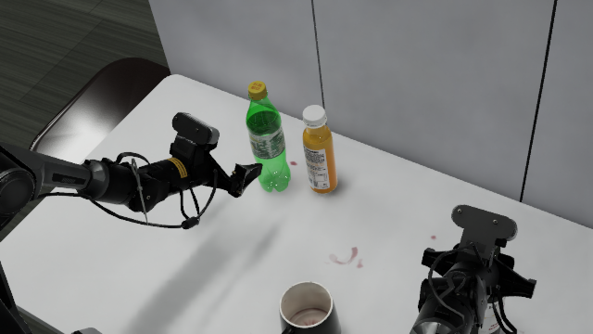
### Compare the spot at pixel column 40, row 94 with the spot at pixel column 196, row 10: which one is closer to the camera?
The spot at pixel column 196, row 10.

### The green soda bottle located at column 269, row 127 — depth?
About 1.35 m.

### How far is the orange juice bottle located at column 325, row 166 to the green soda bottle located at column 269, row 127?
About 0.13 m.

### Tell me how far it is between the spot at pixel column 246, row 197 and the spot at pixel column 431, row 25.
About 0.48 m.

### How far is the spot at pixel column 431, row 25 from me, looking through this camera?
About 1.23 m.

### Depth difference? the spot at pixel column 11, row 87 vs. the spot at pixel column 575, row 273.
About 1.63 m.

